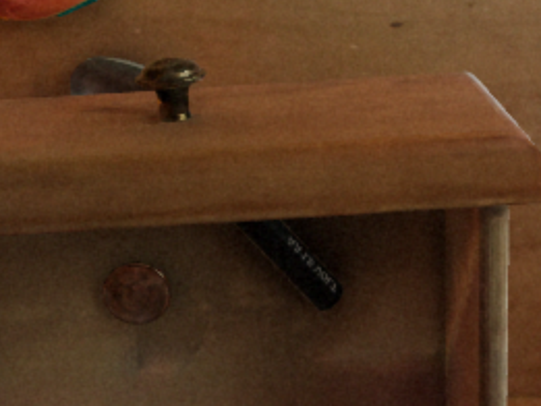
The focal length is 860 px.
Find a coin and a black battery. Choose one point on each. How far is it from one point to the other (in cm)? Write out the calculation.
Coin: at (150, 295), depth ≈ 30.4 cm
Black battery: at (307, 274), depth ≈ 28.9 cm
Offset across the image ≈ 5.7 cm
Depth offset = 30.4 − 28.9 = 1.5 cm
Distance = √(offset across the image² + depth offset²) = √(5.7² + 1.5²) = 5.9 cm
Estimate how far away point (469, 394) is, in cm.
27.2
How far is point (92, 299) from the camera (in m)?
0.308
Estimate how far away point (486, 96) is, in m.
0.268
